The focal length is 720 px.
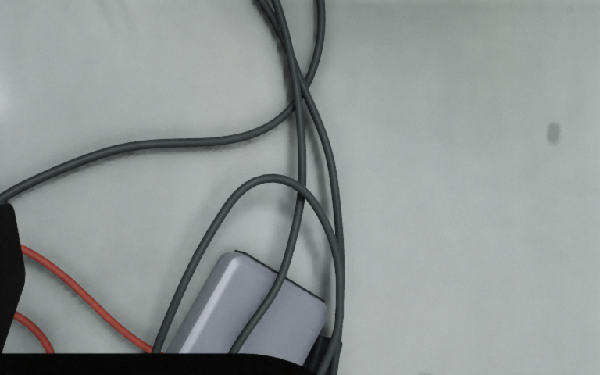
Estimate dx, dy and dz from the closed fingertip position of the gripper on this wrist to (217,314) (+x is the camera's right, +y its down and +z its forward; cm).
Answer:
(-4.4, 5.2, 22.8)

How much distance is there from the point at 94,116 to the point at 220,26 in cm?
7.9

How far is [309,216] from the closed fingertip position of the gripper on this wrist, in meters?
0.270

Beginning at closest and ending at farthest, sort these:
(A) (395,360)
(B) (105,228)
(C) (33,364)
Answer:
(C) (33,364)
(B) (105,228)
(A) (395,360)

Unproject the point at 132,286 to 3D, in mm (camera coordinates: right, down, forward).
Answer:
(-81, 48, 348)

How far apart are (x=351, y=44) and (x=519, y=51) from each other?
0.383 feet

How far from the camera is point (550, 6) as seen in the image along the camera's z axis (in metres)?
0.455

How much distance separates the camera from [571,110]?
0.462 m

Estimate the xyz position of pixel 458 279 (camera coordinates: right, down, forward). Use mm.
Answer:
(94, 54, 426)

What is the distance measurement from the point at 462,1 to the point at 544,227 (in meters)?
0.149

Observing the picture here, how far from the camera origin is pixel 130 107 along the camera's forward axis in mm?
348

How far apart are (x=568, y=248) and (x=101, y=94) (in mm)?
303

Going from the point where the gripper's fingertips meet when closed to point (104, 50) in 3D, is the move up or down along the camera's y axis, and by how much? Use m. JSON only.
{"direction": "up", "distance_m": 0.074}

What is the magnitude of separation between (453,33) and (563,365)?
22.1cm

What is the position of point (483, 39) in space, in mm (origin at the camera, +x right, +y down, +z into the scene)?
(110, -89, 434)

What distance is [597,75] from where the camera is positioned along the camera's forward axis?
18.56 inches

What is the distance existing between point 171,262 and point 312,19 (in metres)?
0.149

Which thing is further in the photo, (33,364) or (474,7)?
(474,7)

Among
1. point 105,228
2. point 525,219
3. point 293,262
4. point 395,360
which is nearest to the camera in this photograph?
point 105,228

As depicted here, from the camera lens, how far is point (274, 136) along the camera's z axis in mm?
378

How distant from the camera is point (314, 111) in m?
0.370

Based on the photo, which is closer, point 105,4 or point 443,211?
point 105,4

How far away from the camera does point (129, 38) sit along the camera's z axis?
348mm

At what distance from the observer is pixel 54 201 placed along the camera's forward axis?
333 millimetres

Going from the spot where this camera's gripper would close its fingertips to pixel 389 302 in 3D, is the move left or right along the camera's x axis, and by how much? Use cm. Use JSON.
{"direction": "right", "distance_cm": 4.6}

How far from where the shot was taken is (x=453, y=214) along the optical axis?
425 millimetres

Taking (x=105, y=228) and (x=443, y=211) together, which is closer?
(x=105, y=228)
